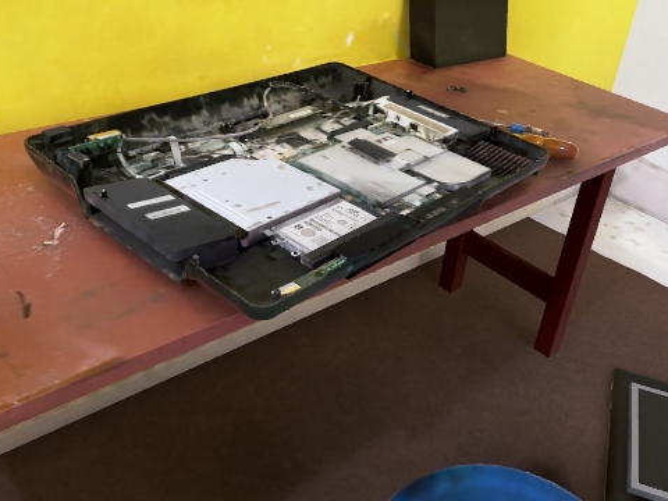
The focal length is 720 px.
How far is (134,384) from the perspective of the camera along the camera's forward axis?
1180 millimetres

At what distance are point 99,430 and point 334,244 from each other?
25.72 inches

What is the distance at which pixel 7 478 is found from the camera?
1035 mm

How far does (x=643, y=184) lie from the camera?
185.7cm

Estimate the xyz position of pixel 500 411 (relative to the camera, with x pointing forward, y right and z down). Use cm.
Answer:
(121.1, 28.2, 27.3)

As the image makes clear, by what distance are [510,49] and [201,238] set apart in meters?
1.048

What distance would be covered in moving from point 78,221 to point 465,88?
65.4 cm

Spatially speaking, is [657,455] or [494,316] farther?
[494,316]

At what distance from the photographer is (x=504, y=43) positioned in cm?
128.6

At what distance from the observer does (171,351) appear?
0.580 m

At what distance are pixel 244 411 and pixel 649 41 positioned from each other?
1325 millimetres

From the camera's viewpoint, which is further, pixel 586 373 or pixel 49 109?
pixel 586 373

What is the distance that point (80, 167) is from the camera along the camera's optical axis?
72.9 cm

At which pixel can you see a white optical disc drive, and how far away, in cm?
[252, 192], 73.8 cm

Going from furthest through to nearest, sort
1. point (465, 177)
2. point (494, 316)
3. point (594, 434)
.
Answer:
point (494, 316)
point (594, 434)
point (465, 177)

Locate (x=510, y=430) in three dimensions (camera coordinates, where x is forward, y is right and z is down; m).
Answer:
(1.174, 0.290, 0.297)

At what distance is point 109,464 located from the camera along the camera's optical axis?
106.7 cm

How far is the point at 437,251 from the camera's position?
5.246 ft
